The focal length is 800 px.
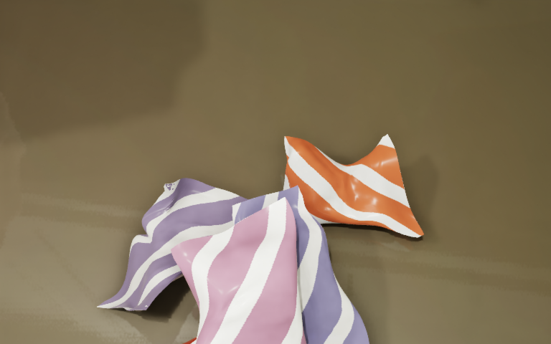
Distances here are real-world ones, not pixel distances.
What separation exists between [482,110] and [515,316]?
0.149 metres

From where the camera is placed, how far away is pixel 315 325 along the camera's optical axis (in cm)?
48.6

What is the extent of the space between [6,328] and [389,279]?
0.249 metres

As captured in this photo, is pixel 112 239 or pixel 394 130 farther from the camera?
pixel 394 130

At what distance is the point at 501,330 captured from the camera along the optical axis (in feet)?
1.702

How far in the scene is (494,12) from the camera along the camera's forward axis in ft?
1.996

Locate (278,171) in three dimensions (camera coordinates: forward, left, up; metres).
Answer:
(0.555, -0.002, 0.000)

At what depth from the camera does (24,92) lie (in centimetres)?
57.3

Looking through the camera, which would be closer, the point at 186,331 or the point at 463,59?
the point at 186,331

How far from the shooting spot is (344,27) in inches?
23.62

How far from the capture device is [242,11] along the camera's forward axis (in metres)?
0.603

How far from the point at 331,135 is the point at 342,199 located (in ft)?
0.198

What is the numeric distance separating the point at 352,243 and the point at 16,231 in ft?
0.734

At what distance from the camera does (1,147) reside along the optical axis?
55.6 cm

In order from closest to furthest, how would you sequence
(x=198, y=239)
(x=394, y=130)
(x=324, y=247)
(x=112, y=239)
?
(x=198, y=239) < (x=324, y=247) < (x=112, y=239) < (x=394, y=130)

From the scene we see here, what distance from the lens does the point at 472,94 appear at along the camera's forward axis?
58.2cm

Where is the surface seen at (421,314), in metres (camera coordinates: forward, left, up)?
(0.521, -0.095, -0.092)

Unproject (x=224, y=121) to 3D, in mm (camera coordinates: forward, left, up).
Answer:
(568, 36, 36)

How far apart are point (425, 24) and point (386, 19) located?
0.098 feet

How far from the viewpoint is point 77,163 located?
55.4 centimetres

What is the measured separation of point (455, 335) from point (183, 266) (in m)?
0.188

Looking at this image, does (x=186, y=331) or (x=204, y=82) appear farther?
(x=204, y=82)

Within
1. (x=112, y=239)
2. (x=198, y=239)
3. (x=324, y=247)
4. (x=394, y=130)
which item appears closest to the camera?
(x=198, y=239)
